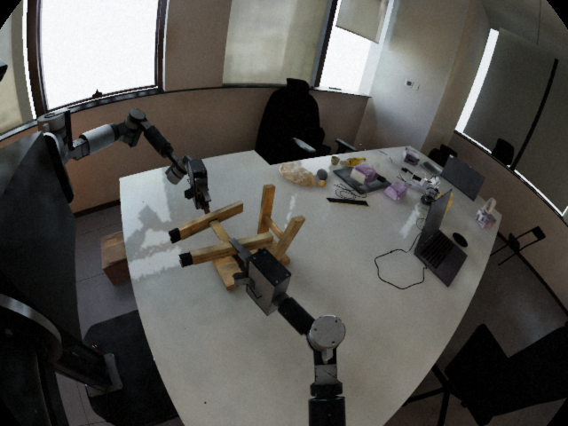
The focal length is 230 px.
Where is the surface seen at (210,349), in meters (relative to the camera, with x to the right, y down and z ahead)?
(-0.191, 0.356, 0.517)

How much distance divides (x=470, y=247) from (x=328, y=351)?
123.5cm

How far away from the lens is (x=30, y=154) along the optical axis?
0.22m

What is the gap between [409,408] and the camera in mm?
926

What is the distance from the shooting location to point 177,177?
81.6 centimetres

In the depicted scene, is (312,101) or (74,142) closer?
(74,142)

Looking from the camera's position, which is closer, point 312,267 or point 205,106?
point 312,267

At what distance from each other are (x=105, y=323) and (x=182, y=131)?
1589mm

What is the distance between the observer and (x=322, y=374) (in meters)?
0.33

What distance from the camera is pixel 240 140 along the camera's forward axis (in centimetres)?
220.6

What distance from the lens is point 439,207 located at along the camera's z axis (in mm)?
917

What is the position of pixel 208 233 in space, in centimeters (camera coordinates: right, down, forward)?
(-27.7, 7.6, 81.9)

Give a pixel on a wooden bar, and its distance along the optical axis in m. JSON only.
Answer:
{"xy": [202, 224], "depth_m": 0.591}

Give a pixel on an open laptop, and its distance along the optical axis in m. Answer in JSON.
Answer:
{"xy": [429, 253], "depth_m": 0.910}

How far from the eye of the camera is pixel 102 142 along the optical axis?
643 millimetres

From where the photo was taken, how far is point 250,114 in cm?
207.3

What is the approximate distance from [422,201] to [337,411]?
4.370 ft

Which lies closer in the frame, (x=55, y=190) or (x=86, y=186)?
(x=55, y=190)

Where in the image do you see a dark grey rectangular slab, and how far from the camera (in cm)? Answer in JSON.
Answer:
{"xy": [358, 188], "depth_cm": 120.1}

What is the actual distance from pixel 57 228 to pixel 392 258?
1069 millimetres
